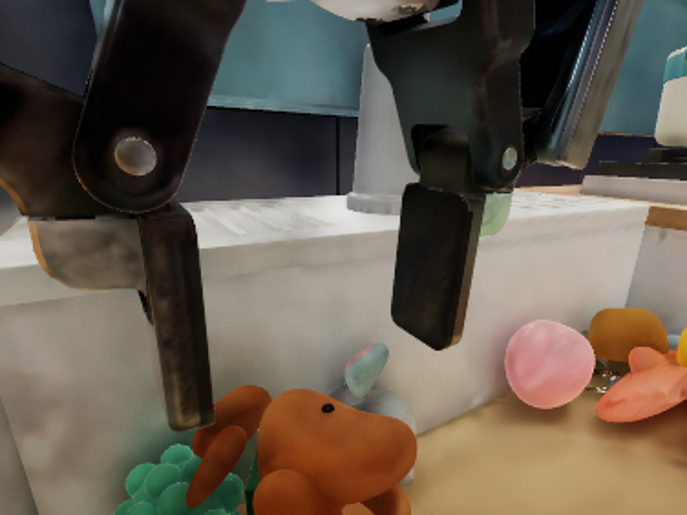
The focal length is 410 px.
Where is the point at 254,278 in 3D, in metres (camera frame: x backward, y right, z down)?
(-0.142, -0.029, 0.009)

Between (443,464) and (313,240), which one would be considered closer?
(313,240)

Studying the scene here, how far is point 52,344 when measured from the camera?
4.69 inches

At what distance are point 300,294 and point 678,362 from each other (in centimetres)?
18.6

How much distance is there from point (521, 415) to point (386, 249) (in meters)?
0.12

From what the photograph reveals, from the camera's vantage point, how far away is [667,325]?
0.25 meters

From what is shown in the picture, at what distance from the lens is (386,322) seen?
173 millimetres

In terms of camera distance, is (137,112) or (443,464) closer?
(137,112)

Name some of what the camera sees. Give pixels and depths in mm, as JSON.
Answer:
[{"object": "pink ball shaped toy", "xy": [545, 377], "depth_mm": 182}]

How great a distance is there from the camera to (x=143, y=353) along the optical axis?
13.1cm

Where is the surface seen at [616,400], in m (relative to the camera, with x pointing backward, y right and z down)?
(-0.171, 0.123, 0.066)

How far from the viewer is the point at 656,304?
251mm

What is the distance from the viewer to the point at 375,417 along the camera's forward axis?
0.326ft

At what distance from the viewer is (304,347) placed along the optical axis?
157 millimetres

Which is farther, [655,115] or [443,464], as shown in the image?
[655,115]

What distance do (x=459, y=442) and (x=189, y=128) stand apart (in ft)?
0.61

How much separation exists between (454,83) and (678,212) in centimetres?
23.9

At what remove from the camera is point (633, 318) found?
0.22m
